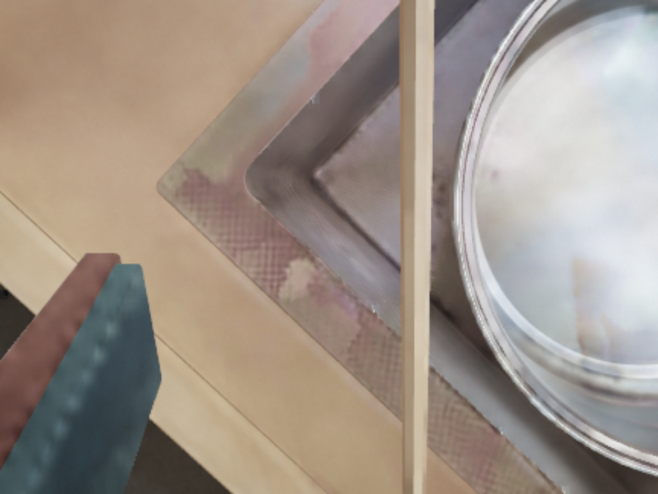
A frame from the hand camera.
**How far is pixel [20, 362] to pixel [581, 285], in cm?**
~45.3 cm

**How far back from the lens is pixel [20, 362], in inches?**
Approximately 2.5 in.

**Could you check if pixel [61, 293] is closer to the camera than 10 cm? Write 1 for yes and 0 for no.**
1

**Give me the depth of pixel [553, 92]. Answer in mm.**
The camera is 448 mm from pixel [553, 92].

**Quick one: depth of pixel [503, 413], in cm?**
The depth is 31.9 cm.

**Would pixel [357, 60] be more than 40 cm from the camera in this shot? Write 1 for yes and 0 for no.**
0

